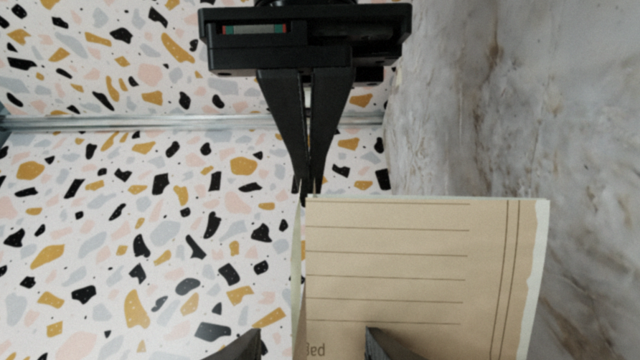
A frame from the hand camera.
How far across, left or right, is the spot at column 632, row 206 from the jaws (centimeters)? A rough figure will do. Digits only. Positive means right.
16
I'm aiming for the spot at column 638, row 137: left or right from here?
right
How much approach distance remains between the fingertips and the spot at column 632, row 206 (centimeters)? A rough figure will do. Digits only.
3
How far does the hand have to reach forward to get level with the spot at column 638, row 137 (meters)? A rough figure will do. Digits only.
0.03
